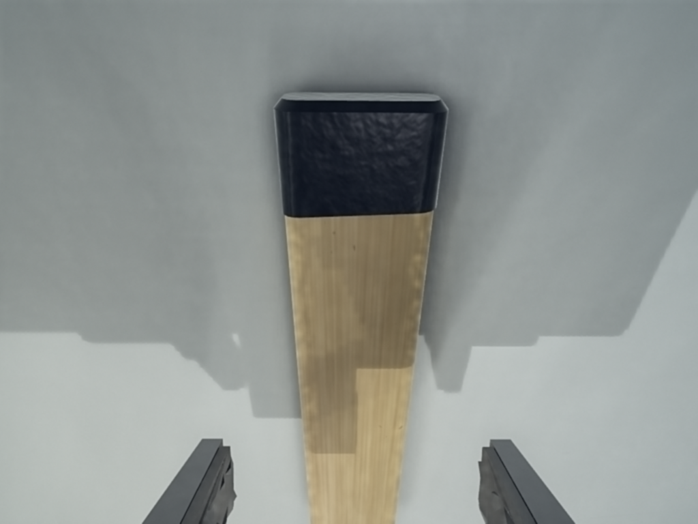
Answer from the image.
Input: How much higher or lower than the tool line is point <136, 210>, as seen by the wrist camera? In m, please. Return JSON. Count up as positive.
Output: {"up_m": 0.056}
Input: How much higher or lower than the tool line is point <356, 334>, as seen by the wrist camera? In m, please. Return JSON. Positive means up.
Output: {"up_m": 0.029}
Input: How much higher or lower than the tool line is point <20, 238>, as seen by the wrist camera? In m, please. Return JSON. Positive means up.
Output: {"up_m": 0.050}
Input: For alignment with point <20, 238>, would you move the gripper left or right? Return JSON.
Output: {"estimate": "left"}
Input: How far into the scene is point <356, 334>, counting from the camera? In m, please. Return JSON.
Output: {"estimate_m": 0.089}
Input: Quick one: is point <136, 210> leftward of the tool tip? Return JSON.
Output: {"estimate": true}
